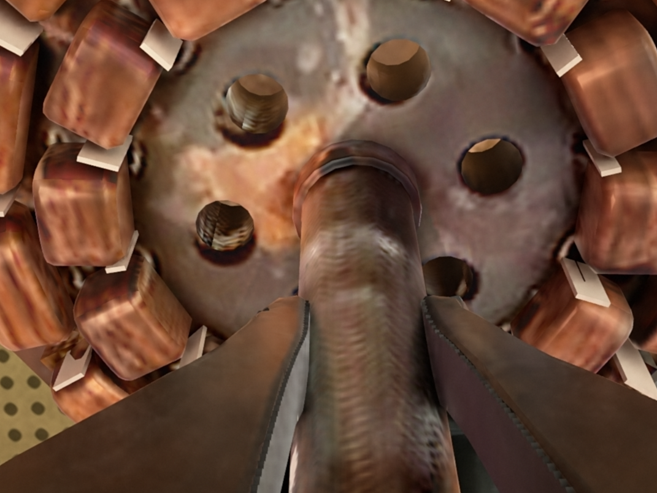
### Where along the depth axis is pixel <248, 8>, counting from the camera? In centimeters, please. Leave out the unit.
12.0

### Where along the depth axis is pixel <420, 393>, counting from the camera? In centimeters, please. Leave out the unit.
9.3

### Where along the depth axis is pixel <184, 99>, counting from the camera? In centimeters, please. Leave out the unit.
13.7

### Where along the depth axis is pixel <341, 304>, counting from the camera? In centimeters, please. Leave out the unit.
10.5

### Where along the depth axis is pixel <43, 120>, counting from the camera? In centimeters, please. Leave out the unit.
13.9

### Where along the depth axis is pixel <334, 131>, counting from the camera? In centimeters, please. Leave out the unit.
14.0

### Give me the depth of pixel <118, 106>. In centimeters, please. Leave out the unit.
12.6

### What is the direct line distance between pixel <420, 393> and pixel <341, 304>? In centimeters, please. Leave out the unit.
1.7

